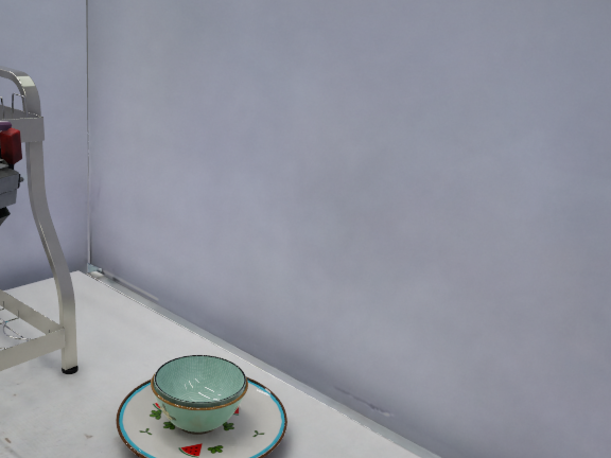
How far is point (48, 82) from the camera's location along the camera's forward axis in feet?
3.719

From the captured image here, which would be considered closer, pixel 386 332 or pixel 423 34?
pixel 423 34

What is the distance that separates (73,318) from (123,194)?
0.366 m

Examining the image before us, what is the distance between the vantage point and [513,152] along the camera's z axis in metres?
0.710

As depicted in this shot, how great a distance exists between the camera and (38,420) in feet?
2.598

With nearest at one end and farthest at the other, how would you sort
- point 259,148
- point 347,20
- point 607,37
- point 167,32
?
point 607,37 → point 347,20 → point 259,148 → point 167,32

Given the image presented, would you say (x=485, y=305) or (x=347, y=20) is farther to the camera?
(x=347, y=20)

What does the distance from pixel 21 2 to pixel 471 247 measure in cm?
84.6

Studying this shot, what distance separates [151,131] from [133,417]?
0.526 m

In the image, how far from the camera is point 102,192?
4.047 ft

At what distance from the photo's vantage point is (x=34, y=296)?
1.116m

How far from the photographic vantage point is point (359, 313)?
0.887m

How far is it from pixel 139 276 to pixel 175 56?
0.428 m

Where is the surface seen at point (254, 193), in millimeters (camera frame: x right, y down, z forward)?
(-80, -55, 974)

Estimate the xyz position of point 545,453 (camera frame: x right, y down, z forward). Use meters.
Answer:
(0.289, 0.270, 0.748)

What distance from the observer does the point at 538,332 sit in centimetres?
72.8

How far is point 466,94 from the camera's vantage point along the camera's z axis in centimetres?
73.3

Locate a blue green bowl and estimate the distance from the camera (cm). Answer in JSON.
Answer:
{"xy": [192, 384], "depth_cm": 82.1}
